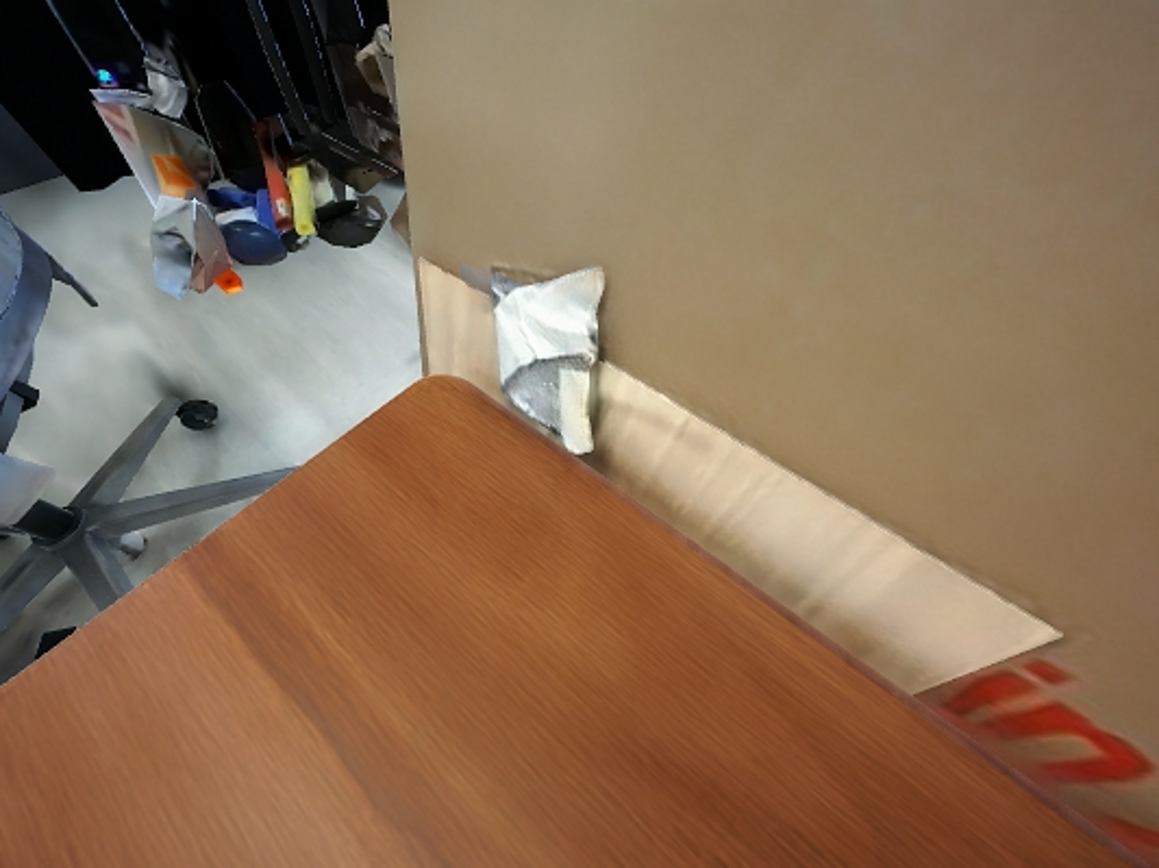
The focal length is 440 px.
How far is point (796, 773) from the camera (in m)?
0.10
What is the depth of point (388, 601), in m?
0.12
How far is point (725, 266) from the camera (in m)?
0.10
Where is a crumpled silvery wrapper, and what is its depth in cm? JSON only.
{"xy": [555, 344], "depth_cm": 14.2}
